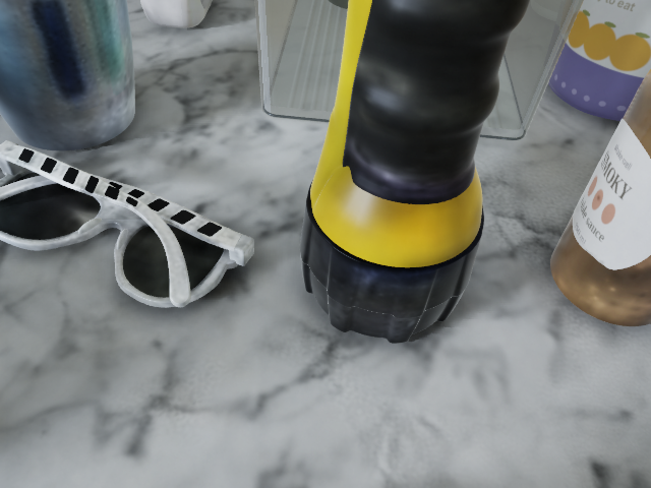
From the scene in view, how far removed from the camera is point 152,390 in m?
0.191

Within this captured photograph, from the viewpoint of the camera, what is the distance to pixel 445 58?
135mm

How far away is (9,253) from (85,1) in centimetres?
10.9

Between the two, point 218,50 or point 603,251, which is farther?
point 218,50

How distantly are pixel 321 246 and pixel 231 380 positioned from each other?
0.191ft

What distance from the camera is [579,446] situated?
18.6cm

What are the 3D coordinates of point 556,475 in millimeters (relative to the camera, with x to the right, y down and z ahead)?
(75, 75, 179)

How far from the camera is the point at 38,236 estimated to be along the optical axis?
23.1cm

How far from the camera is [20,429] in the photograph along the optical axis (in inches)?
7.08

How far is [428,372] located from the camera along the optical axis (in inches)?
7.97

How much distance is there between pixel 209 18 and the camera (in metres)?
0.377

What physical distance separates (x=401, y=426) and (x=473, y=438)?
25mm

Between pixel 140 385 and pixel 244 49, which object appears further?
pixel 244 49

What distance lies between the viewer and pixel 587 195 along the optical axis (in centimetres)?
20.7

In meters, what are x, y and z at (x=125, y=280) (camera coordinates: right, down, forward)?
(-0.078, 0.014, 0.216)

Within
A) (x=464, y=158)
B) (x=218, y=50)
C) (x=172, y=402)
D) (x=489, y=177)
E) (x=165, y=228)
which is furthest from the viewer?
(x=218, y=50)

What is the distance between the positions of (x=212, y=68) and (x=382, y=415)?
0.237m
